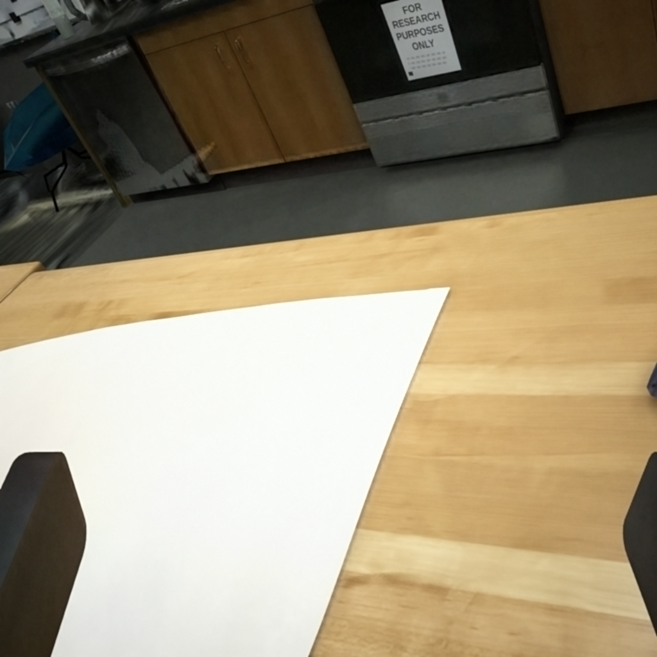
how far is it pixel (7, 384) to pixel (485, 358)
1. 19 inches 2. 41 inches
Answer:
1. 19 inches
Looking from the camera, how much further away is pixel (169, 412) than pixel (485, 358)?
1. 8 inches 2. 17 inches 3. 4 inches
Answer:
3. 4 inches
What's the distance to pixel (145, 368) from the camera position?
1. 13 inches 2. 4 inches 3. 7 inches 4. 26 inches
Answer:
4. 26 inches
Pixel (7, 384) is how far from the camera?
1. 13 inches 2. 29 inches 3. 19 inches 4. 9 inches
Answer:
2. 29 inches
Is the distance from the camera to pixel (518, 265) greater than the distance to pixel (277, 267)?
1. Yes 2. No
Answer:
2. No
